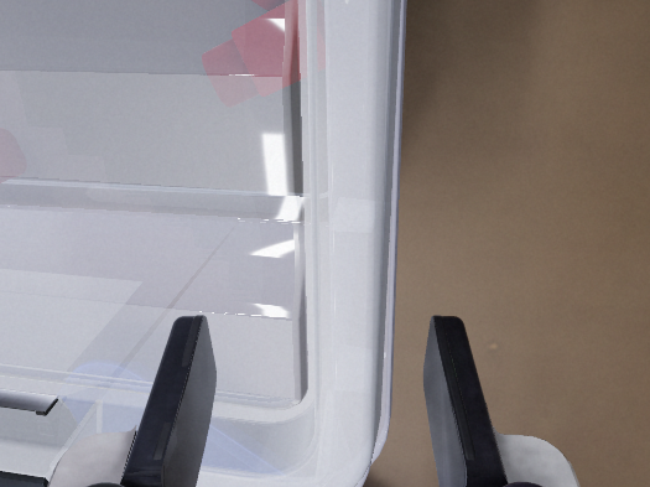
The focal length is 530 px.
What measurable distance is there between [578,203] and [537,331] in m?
0.081

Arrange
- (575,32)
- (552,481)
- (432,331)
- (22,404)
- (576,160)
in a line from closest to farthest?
(552,481) < (432,331) < (22,404) < (575,32) < (576,160)

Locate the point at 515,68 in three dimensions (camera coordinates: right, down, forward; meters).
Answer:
(0.093, -0.085, 0.254)

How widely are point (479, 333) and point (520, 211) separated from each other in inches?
3.19

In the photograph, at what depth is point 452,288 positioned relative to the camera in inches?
12.13

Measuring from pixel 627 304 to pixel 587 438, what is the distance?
100 millimetres

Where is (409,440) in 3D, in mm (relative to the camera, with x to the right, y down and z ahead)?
(58, 136, 363)

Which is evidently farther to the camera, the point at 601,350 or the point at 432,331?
the point at 601,350

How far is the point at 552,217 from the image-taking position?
11.05 inches

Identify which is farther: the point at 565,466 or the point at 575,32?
the point at 575,32

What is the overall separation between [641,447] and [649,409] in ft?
0.103

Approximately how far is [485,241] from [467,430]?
8.64 inches

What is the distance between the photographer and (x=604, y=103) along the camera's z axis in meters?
0.253

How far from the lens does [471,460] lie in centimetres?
8.2

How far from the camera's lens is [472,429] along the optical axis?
0.283 ft

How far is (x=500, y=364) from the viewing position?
324 millimetres

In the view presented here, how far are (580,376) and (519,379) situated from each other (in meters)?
0.035

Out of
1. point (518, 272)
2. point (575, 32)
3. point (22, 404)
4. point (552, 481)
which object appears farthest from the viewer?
point (518, 272)

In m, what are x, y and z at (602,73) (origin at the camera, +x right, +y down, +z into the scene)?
(0.132, -0.081, 0.248)

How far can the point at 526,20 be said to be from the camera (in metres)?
0.245

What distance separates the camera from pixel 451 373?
95 millimetres

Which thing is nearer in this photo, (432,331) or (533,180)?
(432,331)

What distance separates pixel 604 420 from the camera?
0.328 m
